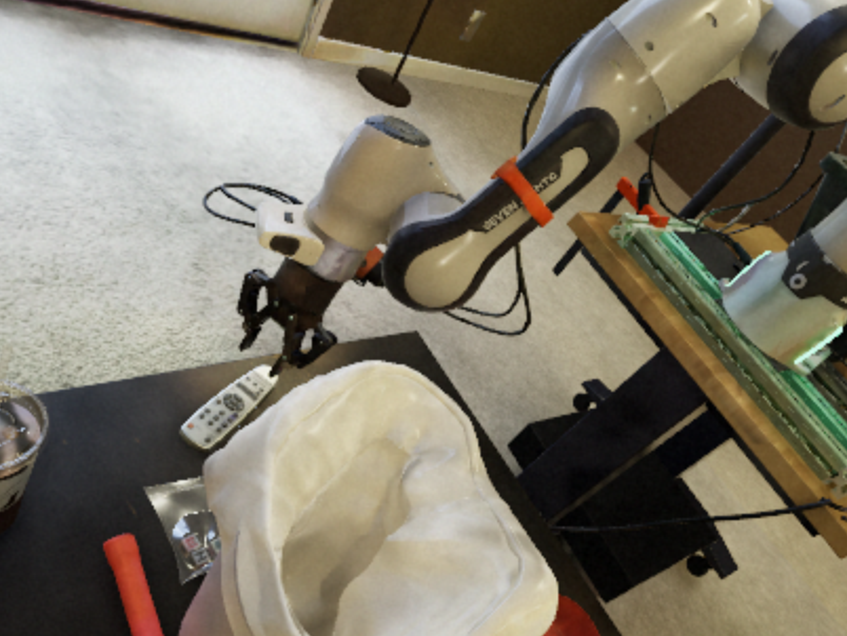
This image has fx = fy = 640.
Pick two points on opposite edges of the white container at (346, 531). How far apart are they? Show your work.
Physical size ≈ 22.4 cm
Edge pixels: (225, 609), (488, 478)
Size in pixels = sqrt((488 - 225)^2 + (609 - 478)^2) = 294 px
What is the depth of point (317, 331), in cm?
77.5
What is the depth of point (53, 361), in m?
1.219
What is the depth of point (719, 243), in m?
1.139
